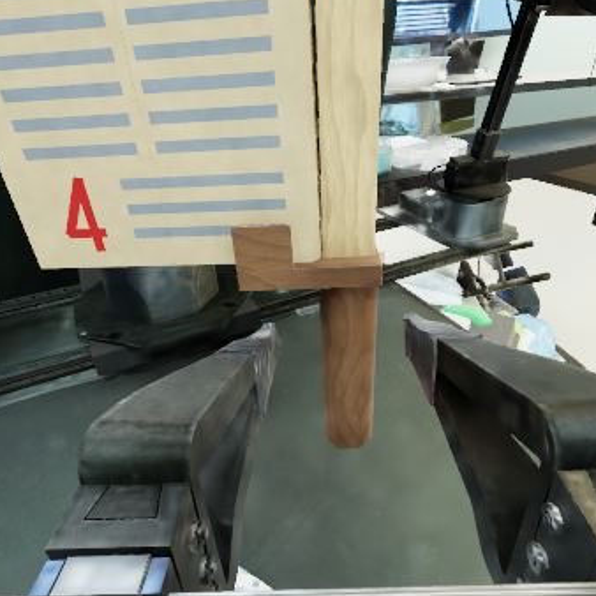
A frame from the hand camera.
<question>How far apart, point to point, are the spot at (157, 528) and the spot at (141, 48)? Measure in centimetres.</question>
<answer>9.8</answer>
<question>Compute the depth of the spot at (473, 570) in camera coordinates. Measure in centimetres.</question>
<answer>28.8</answer>
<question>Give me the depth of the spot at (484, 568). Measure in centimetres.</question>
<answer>28.8</answer>
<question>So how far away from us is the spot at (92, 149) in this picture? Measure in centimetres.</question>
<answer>11.0</answer>
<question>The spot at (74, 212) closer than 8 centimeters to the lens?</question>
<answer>no</answer>
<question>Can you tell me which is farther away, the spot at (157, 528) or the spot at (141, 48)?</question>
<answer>spot at (141, 48)</answer>
